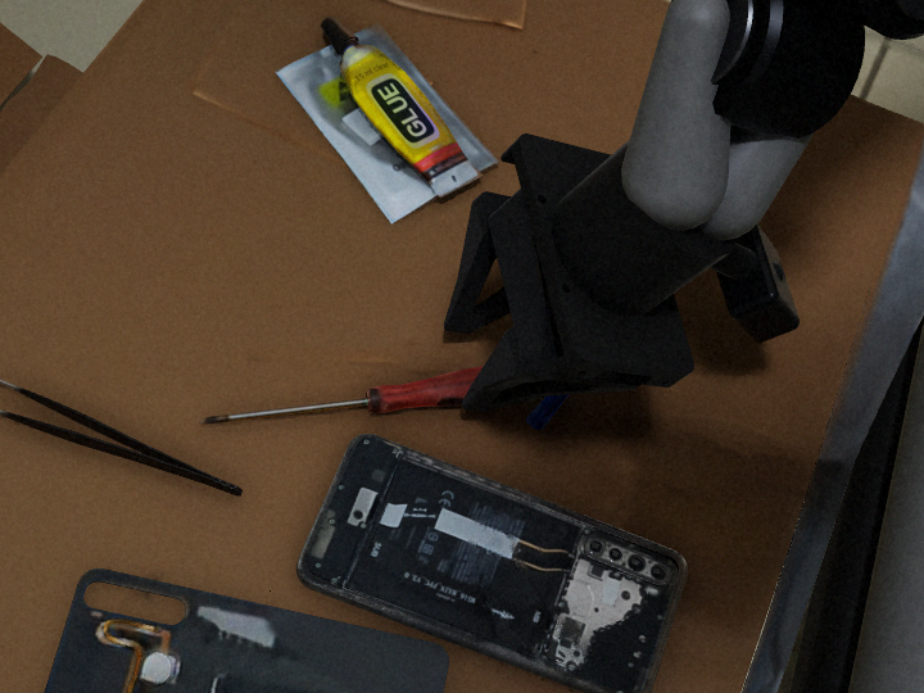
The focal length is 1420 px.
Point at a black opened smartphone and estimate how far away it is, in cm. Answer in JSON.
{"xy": [367, 556], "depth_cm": 60.0}
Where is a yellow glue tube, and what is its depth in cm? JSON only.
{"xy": [445, 171], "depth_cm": 68.4}
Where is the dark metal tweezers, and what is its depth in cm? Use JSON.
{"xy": [168, 461], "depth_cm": 60.1}
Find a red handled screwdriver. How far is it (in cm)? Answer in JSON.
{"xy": [417, 394], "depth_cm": 63.1}
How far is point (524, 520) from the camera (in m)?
0.622
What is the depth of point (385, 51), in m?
0.711
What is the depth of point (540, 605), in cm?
60.8
